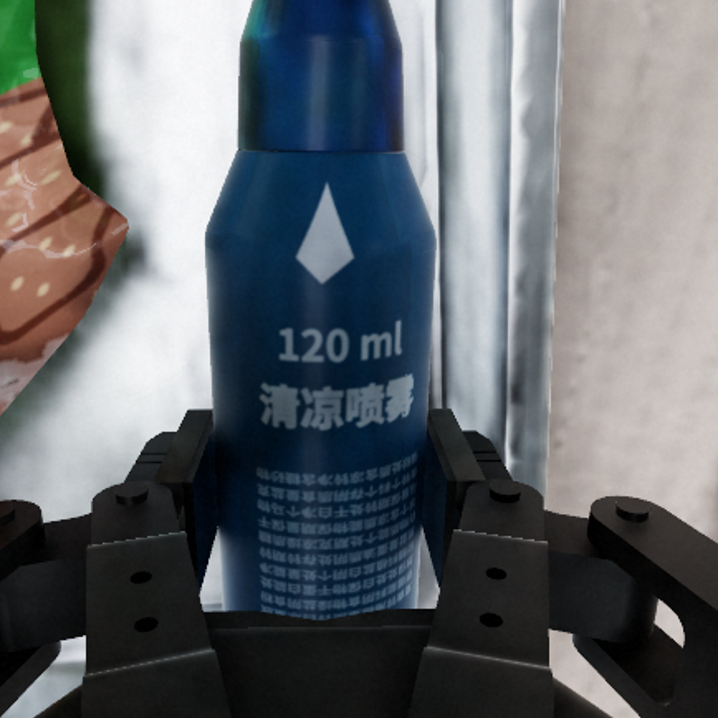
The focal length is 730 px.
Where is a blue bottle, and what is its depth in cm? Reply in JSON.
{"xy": [330, 328], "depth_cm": 11.8}
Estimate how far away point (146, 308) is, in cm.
16.2
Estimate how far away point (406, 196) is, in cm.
12.2
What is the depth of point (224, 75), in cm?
14.7
